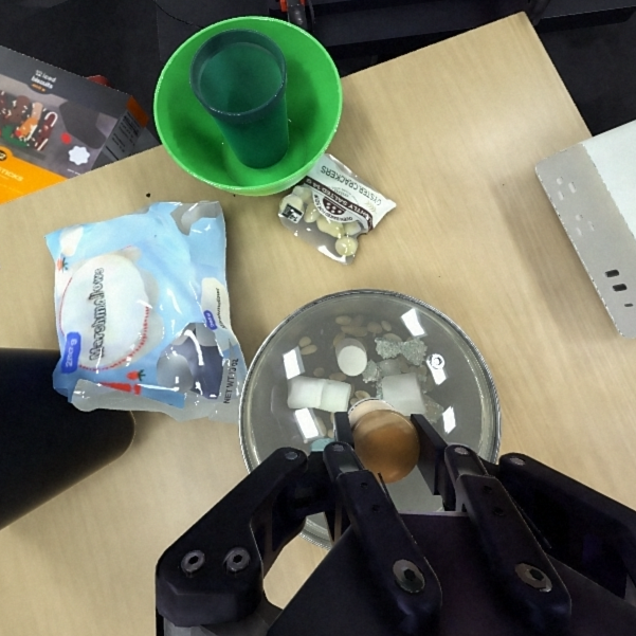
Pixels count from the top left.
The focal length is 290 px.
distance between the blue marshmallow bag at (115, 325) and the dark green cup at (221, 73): 22.8 centimetres
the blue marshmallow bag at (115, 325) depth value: 21.0 centimetres
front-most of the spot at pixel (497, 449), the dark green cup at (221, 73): the spot at pixel (497, 449)
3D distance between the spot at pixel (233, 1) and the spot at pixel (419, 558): 54.4 centimetres
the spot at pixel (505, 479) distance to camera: 10.7 centimetres
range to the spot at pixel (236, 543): 7.3 centimetres
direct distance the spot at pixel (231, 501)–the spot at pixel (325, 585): 3.5 centimetres
